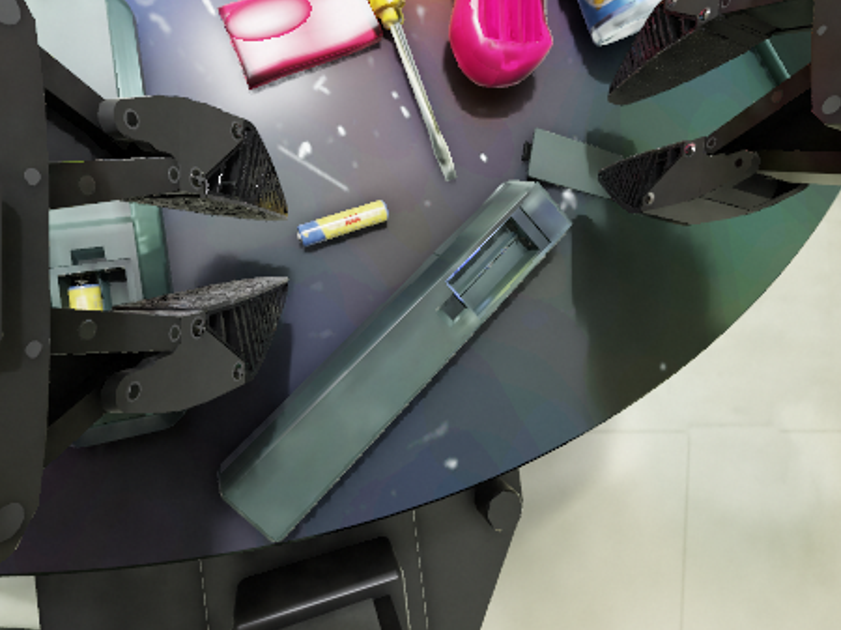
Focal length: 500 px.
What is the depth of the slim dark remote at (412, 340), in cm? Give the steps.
Real size ≈ 20.1 cm
Opposite edges: (239, 514), (553, 200)
Size in pixels = √((553 - 239)² + (514 - 200)²) = 444 px
Distance = focal length · real size / size in pixels = 500 · 20.1 / 444 = 22.6 cm
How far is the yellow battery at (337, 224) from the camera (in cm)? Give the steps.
Real size ≈ 4.4 cm
Opposite edges: (298, 237), (386, 208)
Size in pixels = √((386 - 298)² + (237 - 208)²) = 93 px
Distance = focal length · real size / size in pixels = 500 · 4.4 / 93 = 23.7 cm
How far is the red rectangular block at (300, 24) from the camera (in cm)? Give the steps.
Real size ≈ 6.9 cm
Opposite edges: (233, 49), (368, 0)
Size in pixels = √((368 - 233)² + (49 - 0)²) = 144 px
Distance = focal length · real size / size in pixels = 500 · 6.9 / 144 = 24.0 cm
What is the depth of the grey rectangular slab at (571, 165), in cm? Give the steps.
Real size ≈ 2.8 cm
Opposite edges: (564, 186), (579, 142)
Size in pixels = √((579 - 564)² + (186 - 142)²) = 46 px
Distance = focal length · real size / size in pixels = 500 · 2.8 / 46 = 30.4 cm
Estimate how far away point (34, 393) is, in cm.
6.9
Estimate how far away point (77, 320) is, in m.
0.09
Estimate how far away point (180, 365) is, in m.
0.12
